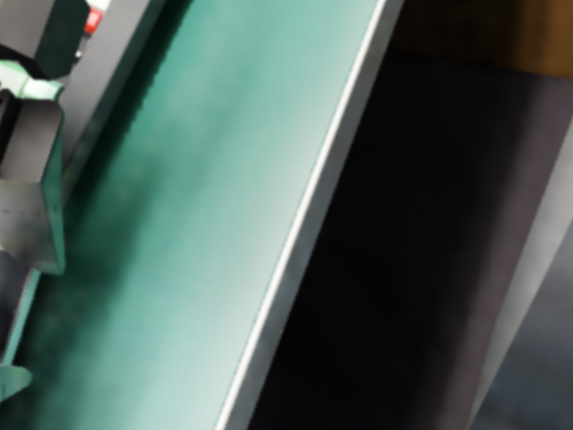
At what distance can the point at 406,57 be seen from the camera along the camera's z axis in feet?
3.58

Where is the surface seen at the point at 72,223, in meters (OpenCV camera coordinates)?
(-0.088, 0.003, 0.277)

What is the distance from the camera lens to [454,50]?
41.46 inches

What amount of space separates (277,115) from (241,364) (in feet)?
0.34

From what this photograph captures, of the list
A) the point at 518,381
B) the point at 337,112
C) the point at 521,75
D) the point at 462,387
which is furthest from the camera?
the point at 521,75

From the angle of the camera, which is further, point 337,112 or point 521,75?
point 521,75

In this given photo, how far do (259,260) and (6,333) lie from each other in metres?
0.10

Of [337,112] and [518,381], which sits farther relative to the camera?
[518,381]

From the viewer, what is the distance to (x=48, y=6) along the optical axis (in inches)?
7.63

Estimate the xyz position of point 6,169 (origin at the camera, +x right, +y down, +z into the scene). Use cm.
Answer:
(-8.4, -1.4, 20.0)

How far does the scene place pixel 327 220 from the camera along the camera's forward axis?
3.264ft

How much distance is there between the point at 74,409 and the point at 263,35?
175 mm

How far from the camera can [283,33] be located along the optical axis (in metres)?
0.30

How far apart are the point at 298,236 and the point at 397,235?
0.72 metres

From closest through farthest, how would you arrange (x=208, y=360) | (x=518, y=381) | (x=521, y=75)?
(x=208, y=360)
(x=518, y=381)
(x=521, y=75)

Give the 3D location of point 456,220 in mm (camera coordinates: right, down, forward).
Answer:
(233, 8, 963)

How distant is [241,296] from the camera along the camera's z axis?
25.1 centimetres

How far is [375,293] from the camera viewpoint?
0.94m

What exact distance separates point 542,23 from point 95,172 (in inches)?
32.25

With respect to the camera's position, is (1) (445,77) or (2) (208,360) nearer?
(2) (208,360)

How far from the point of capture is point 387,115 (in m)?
1.05

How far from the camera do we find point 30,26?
0.19 meters

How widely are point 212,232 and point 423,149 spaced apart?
794 mm
